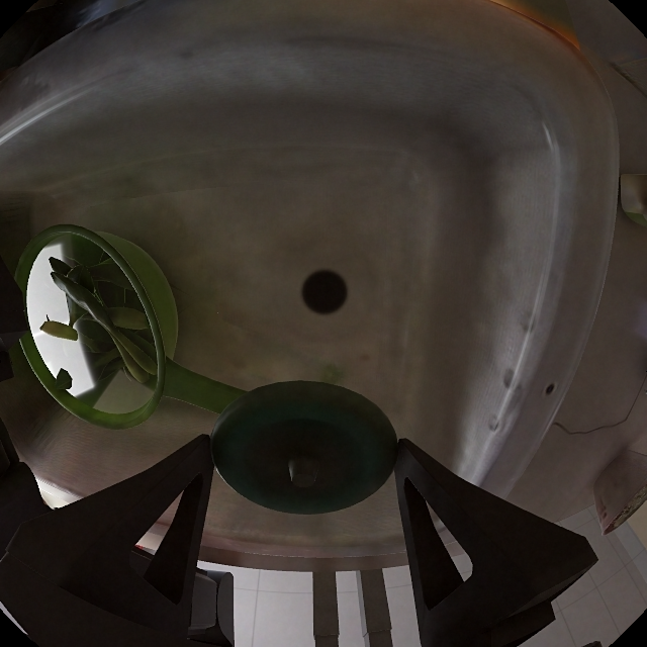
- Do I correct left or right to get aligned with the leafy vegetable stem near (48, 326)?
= left
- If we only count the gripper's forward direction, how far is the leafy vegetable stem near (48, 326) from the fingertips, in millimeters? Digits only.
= 81
